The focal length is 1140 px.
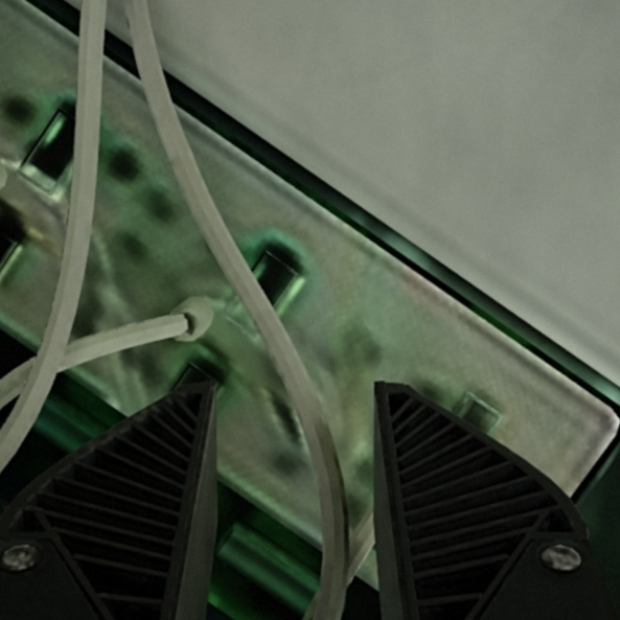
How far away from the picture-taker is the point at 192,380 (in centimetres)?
23.7

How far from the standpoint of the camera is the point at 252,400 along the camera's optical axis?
0.237 metres

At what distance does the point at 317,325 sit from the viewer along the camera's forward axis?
23.5 cm

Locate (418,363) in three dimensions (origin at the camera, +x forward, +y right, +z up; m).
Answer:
(0.235, 0.022, -0.011)

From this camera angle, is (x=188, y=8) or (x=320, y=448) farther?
(x=188, y=8)

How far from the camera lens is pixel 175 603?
0.132 metres

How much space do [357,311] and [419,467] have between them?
0.258 ft

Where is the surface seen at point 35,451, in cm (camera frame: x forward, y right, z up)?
(25.7, -6.1, -3.1)

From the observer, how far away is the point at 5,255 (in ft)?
0.767

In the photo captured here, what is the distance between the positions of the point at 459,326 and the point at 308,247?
35 millimetres

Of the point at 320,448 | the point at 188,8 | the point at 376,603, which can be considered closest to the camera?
the point at 320,448

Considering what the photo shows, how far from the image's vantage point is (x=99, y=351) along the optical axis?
0.660 ft

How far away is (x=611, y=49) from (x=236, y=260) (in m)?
0.088

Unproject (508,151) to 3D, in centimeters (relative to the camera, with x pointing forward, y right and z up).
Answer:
(22.4, 3.9, 3.2)

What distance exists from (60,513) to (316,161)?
10.1 cm

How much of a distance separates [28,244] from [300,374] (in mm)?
78

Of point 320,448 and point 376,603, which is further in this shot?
point 376,603

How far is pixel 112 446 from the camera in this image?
0.544 ft

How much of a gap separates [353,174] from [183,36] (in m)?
0.044

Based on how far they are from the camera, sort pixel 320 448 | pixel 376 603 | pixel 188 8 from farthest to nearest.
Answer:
pixel 376 603
pixel 188 8
pixel 320 448

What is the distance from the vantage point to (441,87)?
0.223m

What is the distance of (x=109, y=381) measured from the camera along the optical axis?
0.238 m
